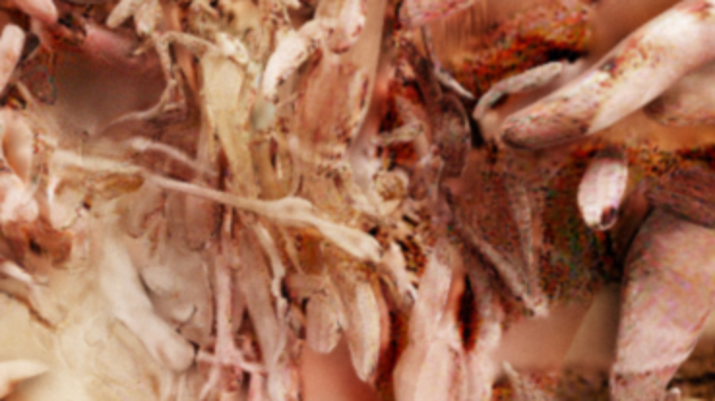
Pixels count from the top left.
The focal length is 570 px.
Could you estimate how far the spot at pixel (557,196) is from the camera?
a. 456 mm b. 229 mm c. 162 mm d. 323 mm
b
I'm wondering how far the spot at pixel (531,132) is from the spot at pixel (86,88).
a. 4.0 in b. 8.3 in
b
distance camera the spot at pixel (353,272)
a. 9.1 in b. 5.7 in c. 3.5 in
a
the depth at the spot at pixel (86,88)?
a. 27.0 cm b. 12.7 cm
a
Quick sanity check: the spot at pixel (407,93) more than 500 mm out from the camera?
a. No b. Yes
a
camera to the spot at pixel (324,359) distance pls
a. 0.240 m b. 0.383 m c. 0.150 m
a
